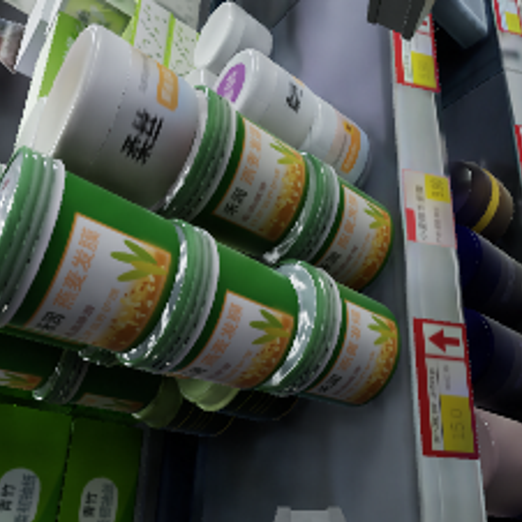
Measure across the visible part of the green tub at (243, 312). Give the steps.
Real size ~ 8.4 cm
Opposite edges: (221, 385), (264, 265)
Size in pixels = sqrt((264 - 221)**2 + (385 - 265)**2) = 127 px
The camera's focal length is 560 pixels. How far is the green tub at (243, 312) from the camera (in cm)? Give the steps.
Distance from the camera = focal length * real size / size in pixels = 560 * 8.4 / 127 = 37.0 cm
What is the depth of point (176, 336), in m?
0.323
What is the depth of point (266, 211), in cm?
39.6
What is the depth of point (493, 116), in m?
0.796
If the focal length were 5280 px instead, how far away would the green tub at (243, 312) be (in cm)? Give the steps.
Distance from the camera = focal length * real size / size in pixels = 5280 * 8.4 / 127 = 349.2 cm
